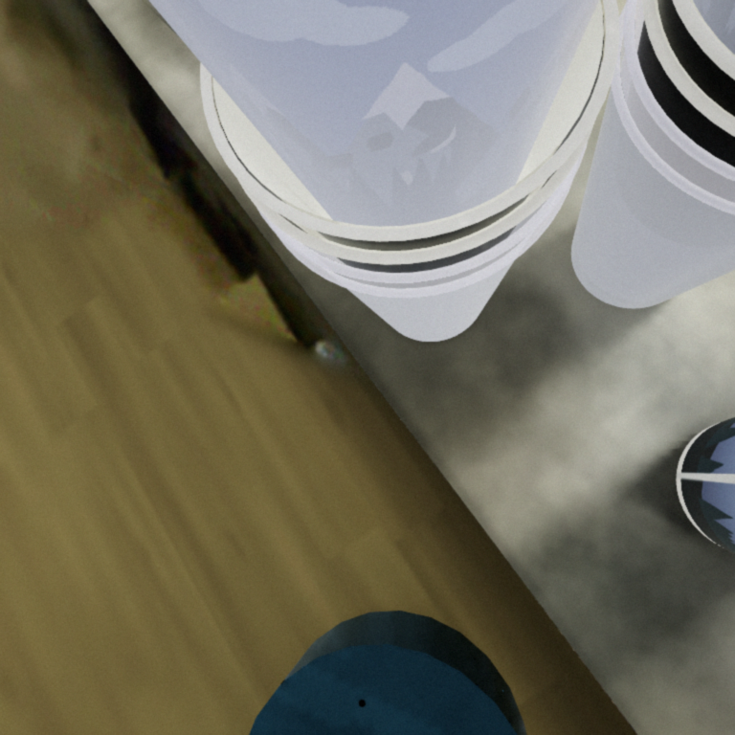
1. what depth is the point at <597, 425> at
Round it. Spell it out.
Twenty-six centimetres.
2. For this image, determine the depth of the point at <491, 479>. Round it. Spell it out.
Twenty-six centimetres.
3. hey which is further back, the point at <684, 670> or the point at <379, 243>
The point at <684, 670>.
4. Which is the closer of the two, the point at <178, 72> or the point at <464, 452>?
The point at <464, 452>.
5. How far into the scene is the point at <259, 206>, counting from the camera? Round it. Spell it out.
Thirteen centimetres.
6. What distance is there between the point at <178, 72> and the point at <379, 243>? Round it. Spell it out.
Twenty-nine centimetres.
